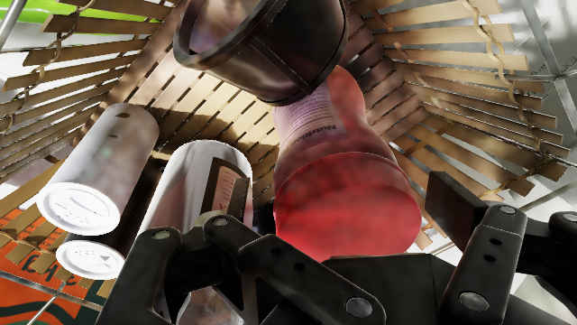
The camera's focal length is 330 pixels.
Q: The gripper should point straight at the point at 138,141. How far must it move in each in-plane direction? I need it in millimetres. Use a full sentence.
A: For the TCP to aim directly at the point at 138,141, the required in-plane correction is 123 mm to the left and 4 mm up.
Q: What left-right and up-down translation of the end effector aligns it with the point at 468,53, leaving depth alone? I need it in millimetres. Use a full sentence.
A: Aligning the claw with the point at 468,53 in the gripper's own frame takes 69 mm to the right and 62 mm up.
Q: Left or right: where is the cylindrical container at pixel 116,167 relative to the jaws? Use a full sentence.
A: Relative to the gripper, the cylindrical container at pixel 116,167 is on the left.
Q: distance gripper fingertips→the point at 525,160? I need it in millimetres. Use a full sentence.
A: Right now, the point at 525,160 is 133 mm from the gripper tips.
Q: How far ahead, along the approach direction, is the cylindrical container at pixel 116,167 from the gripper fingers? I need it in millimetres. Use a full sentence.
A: Measured along the approach axis, the fingertips are short of the cylindrical container at pixel 116,167 by 26 mm.
